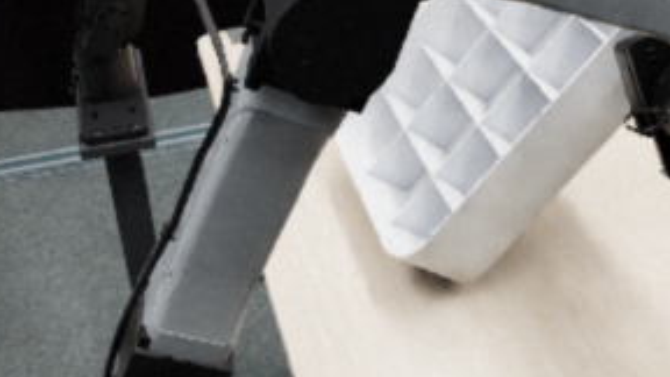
[request] Which is at a greater distance from the camera, point column 136, row 159 or point column 33, row 215?
[reply] Point column 33, row 215
[request] Given point column 608, row 75 and point column 294, row 77, return the one farther from the camera.
[reply] Point column 608, row 75
[request] Which is closer to the camera if you compare point column 59, row 70 and point column 633, row 189?
[reply] Point column 633, row 189
